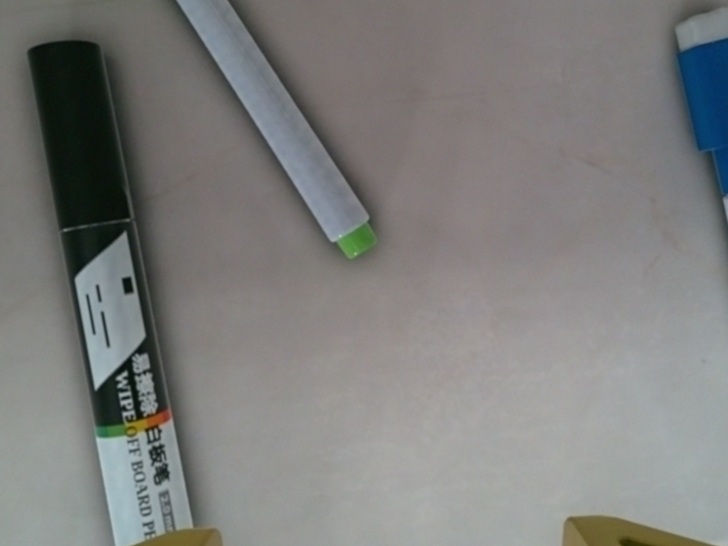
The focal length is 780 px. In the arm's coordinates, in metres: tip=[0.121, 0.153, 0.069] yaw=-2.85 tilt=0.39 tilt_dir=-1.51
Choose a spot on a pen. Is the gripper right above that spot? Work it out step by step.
Pen: pixel (142, 480)
Where the gripper would land: (358, 392)
Gap right in the picture ≈ -0.046 m
Gap up in the picture ≈ -0.012 m
Picture right, in the arm's axes = (cos(yaw), sin(yaw)) = (cos(-2.85), sin(-2.85)) = (-0.958, -0.287)
Picture up, in the arm's axes = (-sin(yaw), cos(yaw)) = (0.287, -0.958)
Move = gap right × picture right + gap up × picture up = -0.046 × (-0.958, -0.287) + (-0.012) × (0.287, -0.958) = (0.041, 0.025) m
New position = tip + move = (0.121, 0.153) + (0.041, 0.025) = (0.162, 0.178) m
Length of the move = √(0.041² + 0.025²) = 0.048 m
Lined up (within 0.02 m)? 0.048 ≥ 0.02, so no
